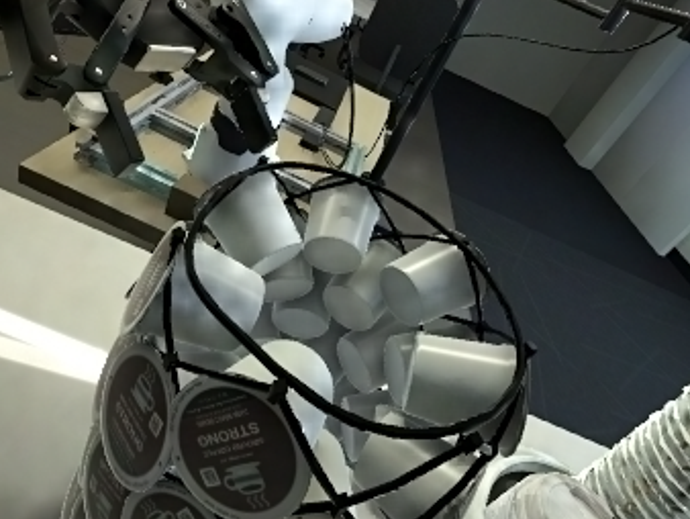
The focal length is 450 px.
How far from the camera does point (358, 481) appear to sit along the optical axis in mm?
221

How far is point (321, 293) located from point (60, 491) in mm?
230

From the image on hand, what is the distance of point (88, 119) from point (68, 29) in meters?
0.155

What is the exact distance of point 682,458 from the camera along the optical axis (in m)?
0.375

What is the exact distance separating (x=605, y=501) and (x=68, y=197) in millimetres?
801

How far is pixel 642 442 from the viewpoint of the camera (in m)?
0.408

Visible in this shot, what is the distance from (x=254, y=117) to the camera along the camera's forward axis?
0.883 ft

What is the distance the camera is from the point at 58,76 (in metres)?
0.181

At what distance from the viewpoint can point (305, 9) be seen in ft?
1.944

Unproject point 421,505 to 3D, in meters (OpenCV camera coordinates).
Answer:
(0.028, 0.095, 0.202)

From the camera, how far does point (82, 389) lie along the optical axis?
14.85 inches

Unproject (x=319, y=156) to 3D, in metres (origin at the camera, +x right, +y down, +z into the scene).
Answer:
(-0.077, -0.278, 1.144)

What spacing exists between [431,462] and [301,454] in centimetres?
4.1

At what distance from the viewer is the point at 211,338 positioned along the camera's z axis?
18.6cm

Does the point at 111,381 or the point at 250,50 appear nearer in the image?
the point at 111,381
